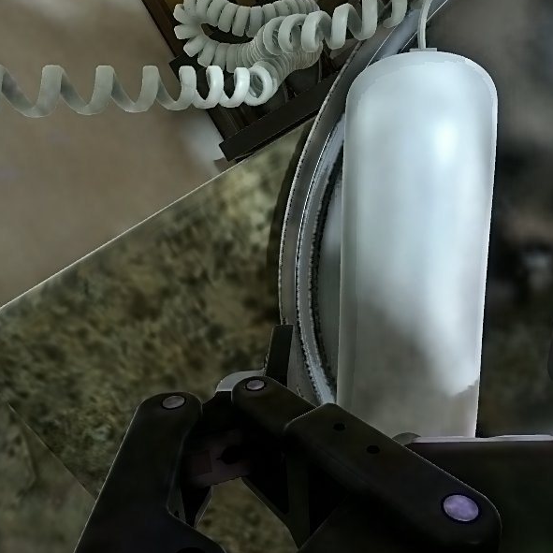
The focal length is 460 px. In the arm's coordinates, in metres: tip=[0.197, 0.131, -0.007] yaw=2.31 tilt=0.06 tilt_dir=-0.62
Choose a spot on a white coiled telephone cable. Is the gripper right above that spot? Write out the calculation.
White coiled telephone cable: at (256, 71)
Where the gripper would land: (412, 317)
Gap right in the image ≈ -0.059 m
Gap up in the image ≈ 0.091 m
Image right, in the arm's axes = (cos(yaw), sin(yaw)) = (cos(2.31), sin(2.31)) = (-0.674, 0.739)
Image up, in the arm's axes = (-sin(yaw), cos(yaw)) = (-0.739, -0.674)
Move = gap right × image right + gap up × image up = -0.059 × (-0.674, 0.739) + 0.091 × (-0.739, -0.674) = (-0.027, -0.105) m
Goal = tip + move = (0.197, 0.131) + (-0.027, -0.105) = (0.170, 0.026) m
Distance to move = √((-0.027)² + (-0.105)²) = 0.108 m
Lined up (within 0.02 m)? 0.108 ≥ 0.02, so no
